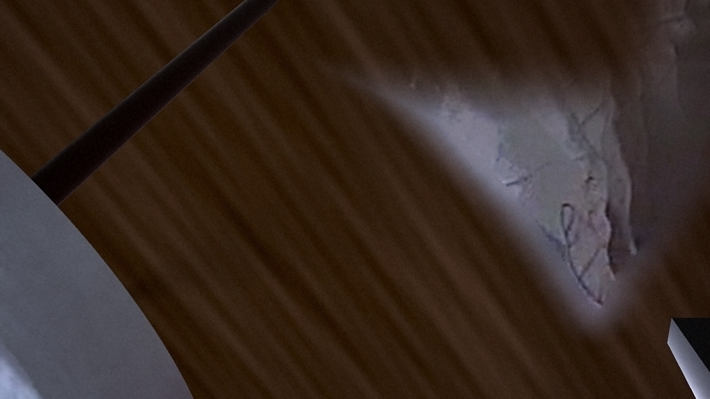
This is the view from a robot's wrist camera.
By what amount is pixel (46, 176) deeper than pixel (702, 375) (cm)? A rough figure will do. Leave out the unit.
40

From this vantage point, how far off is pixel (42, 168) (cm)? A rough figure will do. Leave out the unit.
49

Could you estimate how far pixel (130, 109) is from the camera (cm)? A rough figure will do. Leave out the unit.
57

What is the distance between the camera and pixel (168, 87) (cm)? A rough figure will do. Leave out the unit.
62

